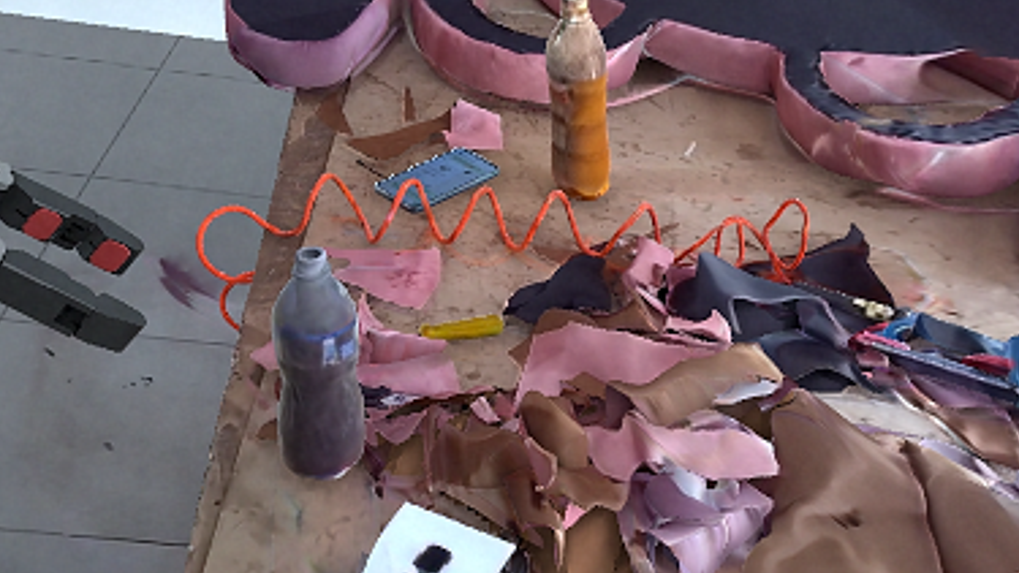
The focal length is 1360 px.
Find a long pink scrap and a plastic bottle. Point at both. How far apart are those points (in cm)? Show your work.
Long pink scrap: pixel (667, 446), depth ~ 136.8 cm
Plastic bottle: pixel (308, 300), depth ~ 123.6 cm
Offset in the image plane ~ 35.5 cm
Depth offset = 136.8 - 123.6 = 13.2 cm
Total distance = sqrt(offset in the image plane**2 + depth offset**2) = sqrt(35.5**2 + 13.2**2) = 37.9 cm
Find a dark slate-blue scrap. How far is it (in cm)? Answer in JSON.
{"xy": [713, 278], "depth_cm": 161.1}
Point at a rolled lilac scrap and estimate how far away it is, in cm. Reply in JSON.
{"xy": [688, 541], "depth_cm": 126.0}
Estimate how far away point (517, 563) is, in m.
1.29
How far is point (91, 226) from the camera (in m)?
1.37
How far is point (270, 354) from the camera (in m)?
1.45
